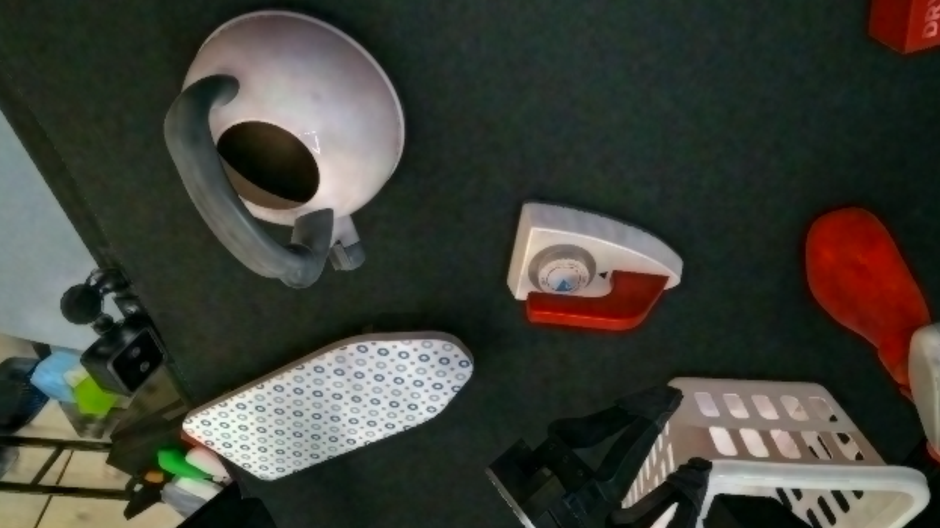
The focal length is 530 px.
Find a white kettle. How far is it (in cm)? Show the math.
Pixel: (240, 107)
Edges: (172, 103), (388, 179)
Size in the image = √((388 − 172)² + (179 − 103)²) = 229 px
Physical size ≈ 11.3 cm
Depth = focal length × physical size / size in the image = 530 × 11.3 / 229 = 26.2 cm
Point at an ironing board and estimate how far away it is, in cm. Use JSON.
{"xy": [279, 441], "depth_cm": 49.2}
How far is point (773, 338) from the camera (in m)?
0.454
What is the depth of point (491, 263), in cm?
40.5
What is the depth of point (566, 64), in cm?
31.1
